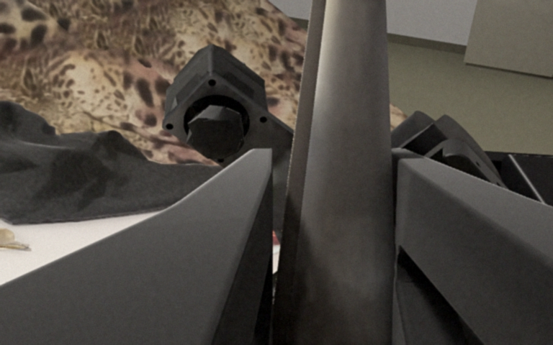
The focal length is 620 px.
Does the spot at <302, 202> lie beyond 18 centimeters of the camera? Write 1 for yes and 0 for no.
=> 0
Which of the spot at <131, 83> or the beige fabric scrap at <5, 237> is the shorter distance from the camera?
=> the beige fabric scrap at <5, 237>
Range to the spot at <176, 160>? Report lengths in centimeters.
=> approximately 163.1 centimeters
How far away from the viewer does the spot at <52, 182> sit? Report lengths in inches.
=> approximately 23.6 inches
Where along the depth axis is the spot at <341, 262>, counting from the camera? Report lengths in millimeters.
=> approximately 74 millimeters
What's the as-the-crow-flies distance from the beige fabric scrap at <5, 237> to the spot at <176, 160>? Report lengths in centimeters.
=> approximately 110.5 centimeters
